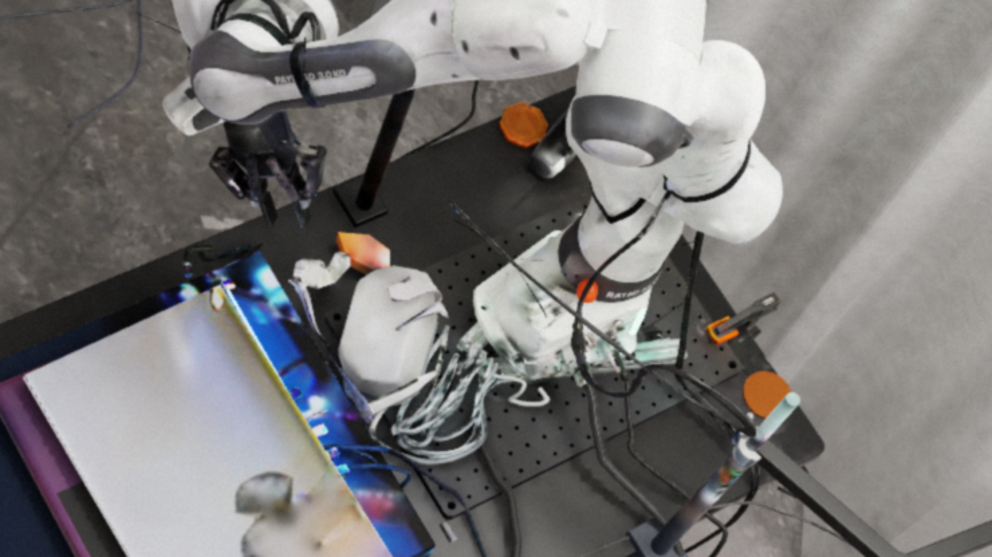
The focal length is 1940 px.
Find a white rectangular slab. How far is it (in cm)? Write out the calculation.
Location: (208, 419)
Edges: (71, 548), (306, 422)
Apparent size = sqrt((306 - 71)^2 + (548 - 422)^2) = 267 px
True size ≈ 29.7 cm
Distance = focal length * true size / apparent size = 1940 * 29.7 / 267 = 215.8 cm
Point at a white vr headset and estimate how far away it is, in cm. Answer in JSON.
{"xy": [397, 311], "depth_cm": 231.3}
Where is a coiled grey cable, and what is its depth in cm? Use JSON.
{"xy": [479, 427], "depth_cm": 234.6}
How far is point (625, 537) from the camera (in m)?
2.36
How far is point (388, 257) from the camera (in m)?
2.43
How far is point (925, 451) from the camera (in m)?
2.89
